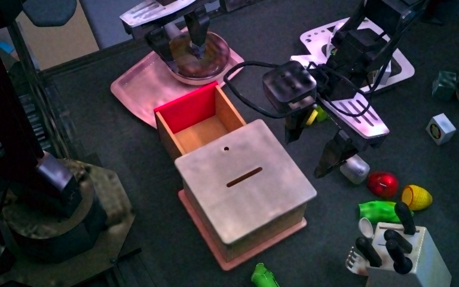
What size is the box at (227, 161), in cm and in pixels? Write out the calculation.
Actual size ≈ 27.2 cm
Endpoints: (187, 94), (277, 243)
Size in the image = √((277 - 187)² + (243 - 94)²) = 174 px
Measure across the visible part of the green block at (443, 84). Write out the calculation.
Actual size ≈ 5.0 cm
Endpoints: (441, 99), (446, 71)
Size in the image = √((446 - 441)² + (99 - 71)²) = 28 px
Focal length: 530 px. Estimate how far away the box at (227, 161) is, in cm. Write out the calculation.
Distance from the camera = focal length × actual size / size in the image = 530 × 27.2 / 174 = 82.9 cm
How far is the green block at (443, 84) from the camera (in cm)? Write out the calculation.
Distance from the camera = focal length × actual size / size in the image = 530 × 5.0 / 28 = 94.6 cm
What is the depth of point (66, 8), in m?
1.32
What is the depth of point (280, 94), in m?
0.56
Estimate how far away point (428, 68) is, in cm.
100.6
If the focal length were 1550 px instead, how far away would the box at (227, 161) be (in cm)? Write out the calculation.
Distance from the camera = focal length × actual size / size in the image = 1550 × 27.2 / 174 = 242.3 cm
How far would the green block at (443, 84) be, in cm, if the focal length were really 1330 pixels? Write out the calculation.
Distance from the camera = focal length × actual size / size in the image = 1330 × 5.0 / 28 = 237.5 cm
